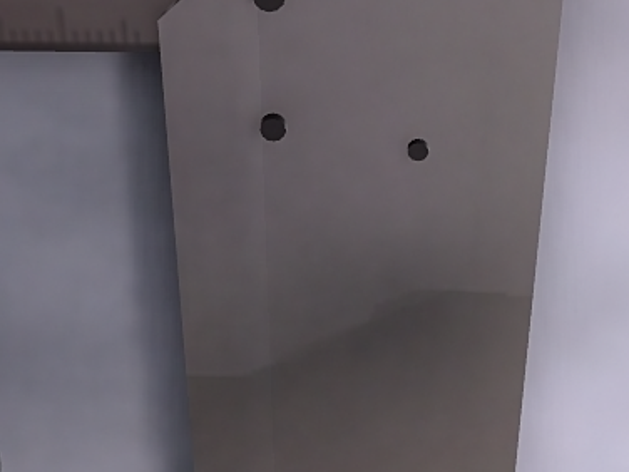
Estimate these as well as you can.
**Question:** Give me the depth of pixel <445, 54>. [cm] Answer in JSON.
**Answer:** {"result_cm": 11.7}

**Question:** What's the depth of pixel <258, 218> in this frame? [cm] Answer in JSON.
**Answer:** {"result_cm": 12.6}

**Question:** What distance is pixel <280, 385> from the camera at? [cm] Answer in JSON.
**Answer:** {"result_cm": 13.7}

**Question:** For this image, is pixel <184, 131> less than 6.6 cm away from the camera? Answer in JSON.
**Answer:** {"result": false}

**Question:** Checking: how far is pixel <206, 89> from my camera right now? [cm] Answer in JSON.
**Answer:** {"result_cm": 11.9}

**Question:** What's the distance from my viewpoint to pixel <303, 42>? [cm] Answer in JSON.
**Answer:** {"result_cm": 11.7}

